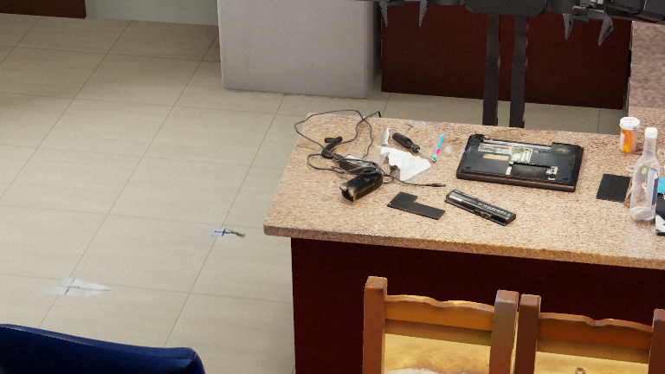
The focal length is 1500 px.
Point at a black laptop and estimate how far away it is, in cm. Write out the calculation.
Location: (485, 164)
Endpoints: (462, 155), (580, 169)
Span in pixels = sqrt((580 - 462)^2 + (169 - 155)^2) = 119 px
Actual span ≈ 34.5 cm
Distance from the camera = focal length * actual span / span in pixels = 1500 * 34.5 / 119 = 434.9 cm
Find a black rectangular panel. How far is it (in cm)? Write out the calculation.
Location: (617, 183)
Endpoints: (599, 185), (627, 190)
Span in pixels = sqrt((627 - 599)^2 + (190 - 185)^2) = 28 px
Actual span ≈ 8.1 cm
Distance from the camera = focal length * actual span / span in pixels = 1500 * 8.1 / 28 = 433.9 cm
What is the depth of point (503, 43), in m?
6.54
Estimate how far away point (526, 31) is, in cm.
503.4
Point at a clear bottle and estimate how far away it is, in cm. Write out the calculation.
Location: (646, 184)
Endpoints: (633, 178), (658, 181)
Span in pixels = sqrt((658 - 633)^2 + (181 - 178)^2) = 25 px
Actual span ≈ 6.8 cm
Distance from the camera = focal length * actual span / span in pixels = 1500 * 6.8 / 25 = 408.0 cm
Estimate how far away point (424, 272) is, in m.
4.38
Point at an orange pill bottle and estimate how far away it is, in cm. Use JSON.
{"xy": [628, 145], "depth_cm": 443.2}
